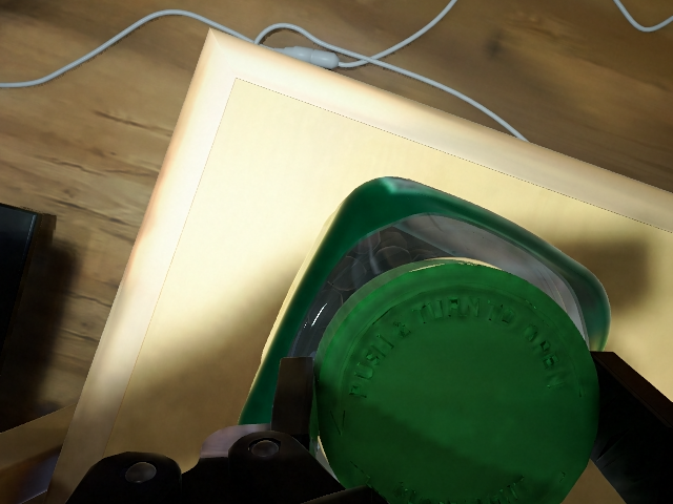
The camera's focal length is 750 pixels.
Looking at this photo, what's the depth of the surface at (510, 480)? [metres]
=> It's 0.150 m away.
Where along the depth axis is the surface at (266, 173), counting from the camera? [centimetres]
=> I'd say 43.4 cm.
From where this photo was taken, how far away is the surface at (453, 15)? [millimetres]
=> Roughly 1225 mm from the viewpoint.
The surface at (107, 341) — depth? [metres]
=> Somewhere near 0.431 m.
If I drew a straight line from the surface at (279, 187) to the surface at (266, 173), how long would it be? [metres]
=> Close to 0.011 m.
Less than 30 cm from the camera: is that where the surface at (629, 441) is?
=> Yep.
